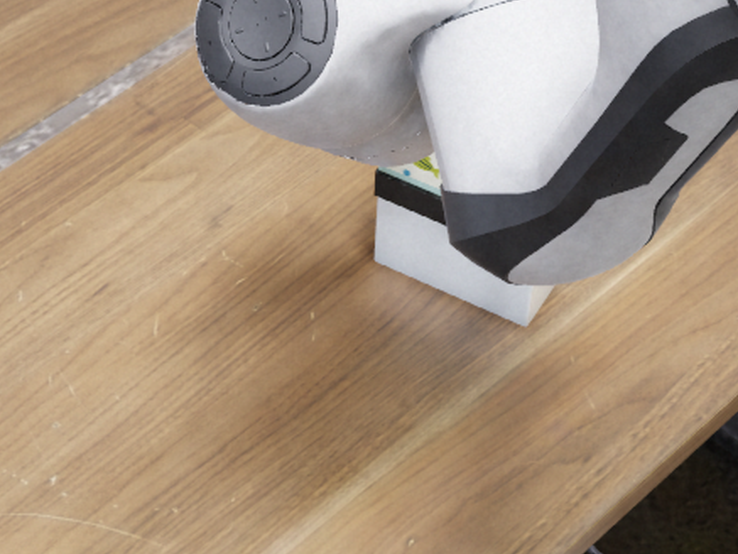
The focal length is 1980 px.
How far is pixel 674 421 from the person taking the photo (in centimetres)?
119.0

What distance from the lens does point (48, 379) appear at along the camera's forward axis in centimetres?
119.5

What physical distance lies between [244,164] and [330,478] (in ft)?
0.87

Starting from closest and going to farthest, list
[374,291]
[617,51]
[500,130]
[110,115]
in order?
[617,51] → [500,130] → [374,291] → [110,115]

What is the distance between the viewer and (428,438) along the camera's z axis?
117.5 cm

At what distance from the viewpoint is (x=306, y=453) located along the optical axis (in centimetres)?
116.5

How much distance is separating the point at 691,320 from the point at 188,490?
1.108 ft

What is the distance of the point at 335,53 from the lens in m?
0.81

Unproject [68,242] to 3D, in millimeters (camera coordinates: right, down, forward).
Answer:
(-192, -22, 1270)

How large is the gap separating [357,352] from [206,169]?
0.605 ft

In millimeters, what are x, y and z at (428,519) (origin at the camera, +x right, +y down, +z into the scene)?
(34, 139, 1136)

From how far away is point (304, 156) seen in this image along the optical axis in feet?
4.37

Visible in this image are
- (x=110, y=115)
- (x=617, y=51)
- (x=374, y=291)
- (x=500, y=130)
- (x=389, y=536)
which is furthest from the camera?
(x=110, y=115)

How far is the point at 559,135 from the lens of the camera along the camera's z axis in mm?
764

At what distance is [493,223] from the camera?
2.684 feet

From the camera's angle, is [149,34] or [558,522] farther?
[149,34]

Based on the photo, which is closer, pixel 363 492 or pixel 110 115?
pixel 363 492

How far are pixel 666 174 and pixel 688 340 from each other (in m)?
0.48

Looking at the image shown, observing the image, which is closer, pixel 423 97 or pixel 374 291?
pixel 423 97

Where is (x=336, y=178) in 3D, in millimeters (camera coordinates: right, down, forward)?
(-21, -66, 1318)

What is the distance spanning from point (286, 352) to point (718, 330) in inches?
10.70

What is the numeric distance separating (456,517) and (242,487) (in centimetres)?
12.5

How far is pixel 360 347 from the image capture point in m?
1.22
